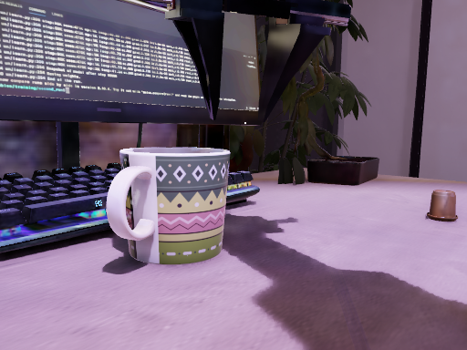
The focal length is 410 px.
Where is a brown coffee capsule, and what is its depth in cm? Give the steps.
Location: (447, 209)
Opposite edges: (442, 189), (442, 221)
Span in pixels = 221 - 189 = 32 px
Real span ~ 3.5 cm
Depth = focal length * real span / span in pixels = 410 * 3.5 / 32 = 44.8 cm
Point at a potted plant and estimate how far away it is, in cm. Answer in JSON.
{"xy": [325, 169], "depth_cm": 69.5}
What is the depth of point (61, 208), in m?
0.326
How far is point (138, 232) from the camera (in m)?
0.268
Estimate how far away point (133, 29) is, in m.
0.453
